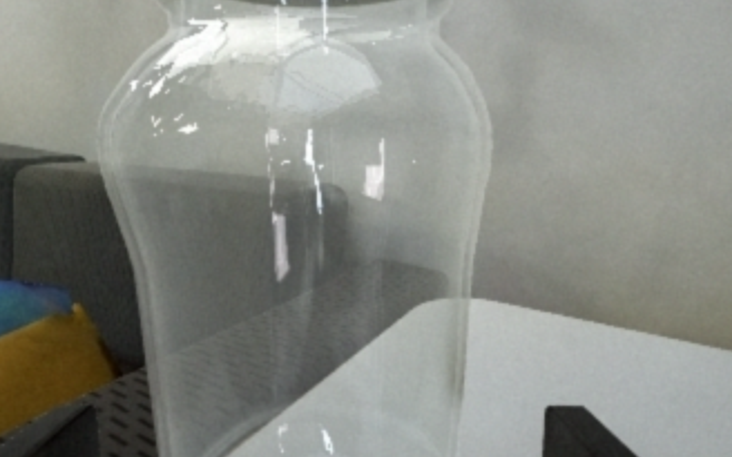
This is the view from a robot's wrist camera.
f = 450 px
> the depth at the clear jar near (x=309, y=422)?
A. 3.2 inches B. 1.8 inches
A. 3.2 inches
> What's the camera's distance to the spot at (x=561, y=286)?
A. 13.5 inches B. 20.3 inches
B. 20.3 inches
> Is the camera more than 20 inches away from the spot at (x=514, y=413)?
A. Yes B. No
B. No
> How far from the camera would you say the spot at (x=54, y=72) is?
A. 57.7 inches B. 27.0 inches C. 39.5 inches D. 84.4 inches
C. 39.5 inches
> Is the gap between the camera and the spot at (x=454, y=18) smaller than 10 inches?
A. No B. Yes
A. No
